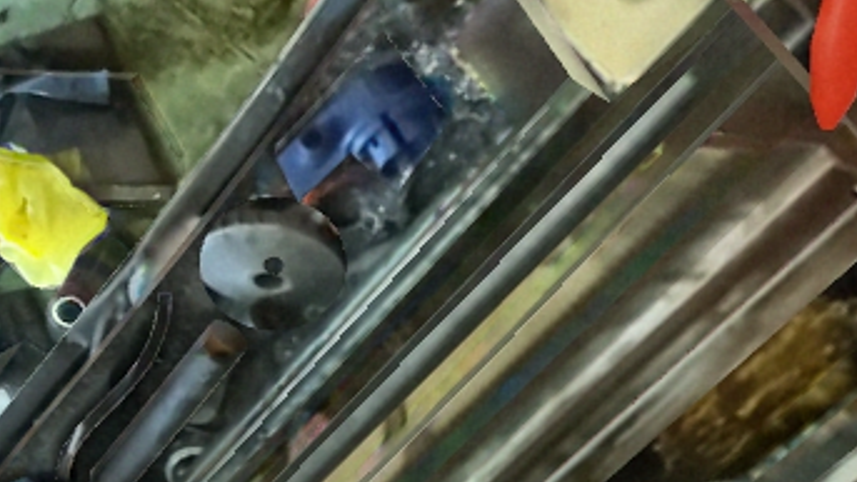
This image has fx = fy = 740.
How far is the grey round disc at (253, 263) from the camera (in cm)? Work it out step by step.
True size ≈ 10.1 cm
Opposite edges: (199, 263), (347, 263)
Apparent size = 347 − 199 = 148 px
Distance from the camera = focal length × true size / apparent size = 740 × 10.1 / 148 = 50.5 cm
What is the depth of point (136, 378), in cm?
52.9
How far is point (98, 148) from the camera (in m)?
0.98
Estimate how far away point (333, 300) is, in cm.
51.7
